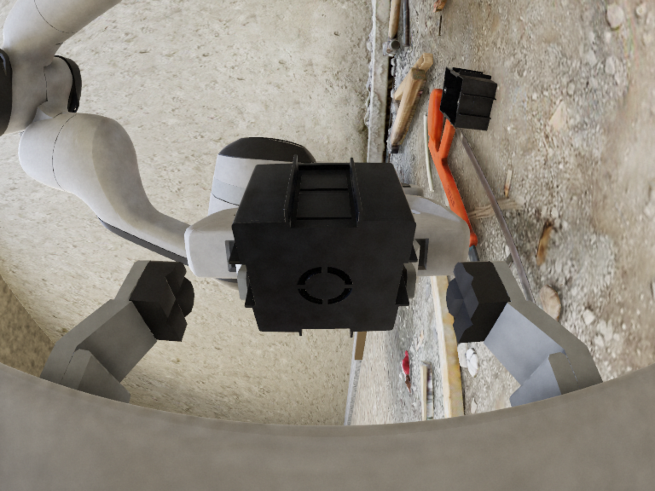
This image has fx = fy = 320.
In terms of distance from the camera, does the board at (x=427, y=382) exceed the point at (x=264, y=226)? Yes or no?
yes
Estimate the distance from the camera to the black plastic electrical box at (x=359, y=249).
11.5cm
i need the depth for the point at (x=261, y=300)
13.3cm
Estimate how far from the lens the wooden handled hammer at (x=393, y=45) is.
67.6cm
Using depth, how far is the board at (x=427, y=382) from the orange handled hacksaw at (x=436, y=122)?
46.8cm
